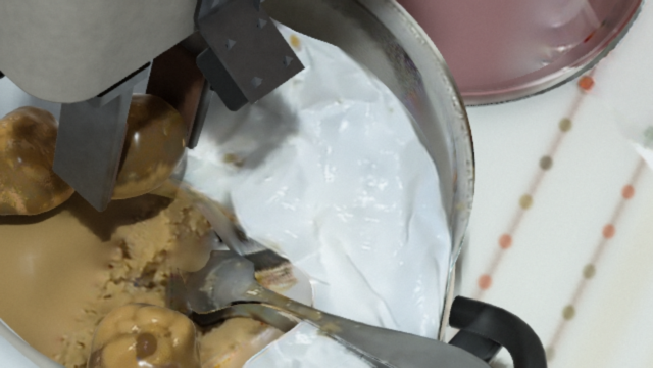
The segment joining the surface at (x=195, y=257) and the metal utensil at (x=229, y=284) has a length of 1 inch.
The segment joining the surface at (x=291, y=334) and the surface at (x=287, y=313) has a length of 2 inches.
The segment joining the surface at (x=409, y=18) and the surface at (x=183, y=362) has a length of 6 inches.
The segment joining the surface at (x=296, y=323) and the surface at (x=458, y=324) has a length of 3 inches.
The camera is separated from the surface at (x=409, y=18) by 37 inches.
